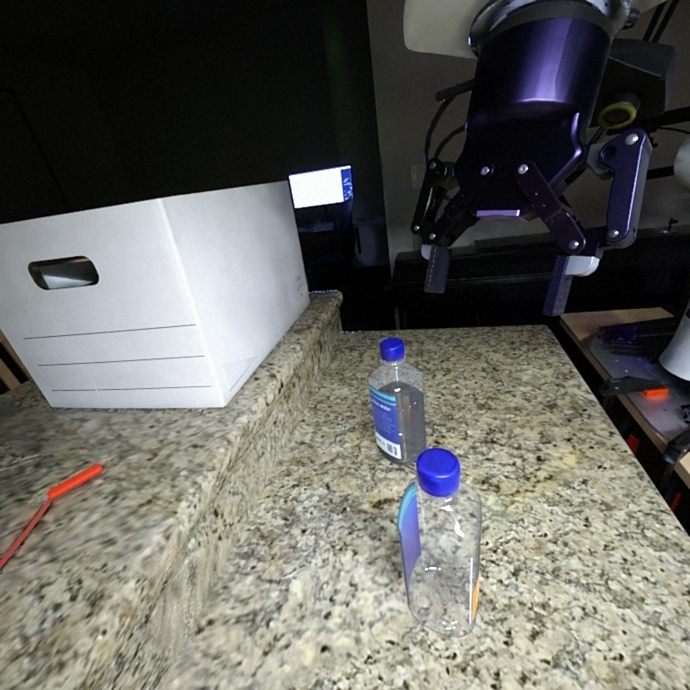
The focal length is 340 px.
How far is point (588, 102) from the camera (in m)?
0.198
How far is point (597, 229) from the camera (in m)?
0.198
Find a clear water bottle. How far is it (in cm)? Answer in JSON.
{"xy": [449, 535], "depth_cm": 23.8}
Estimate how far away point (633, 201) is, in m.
0.182
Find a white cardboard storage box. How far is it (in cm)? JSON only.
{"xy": [241, 293], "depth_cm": 49.6}
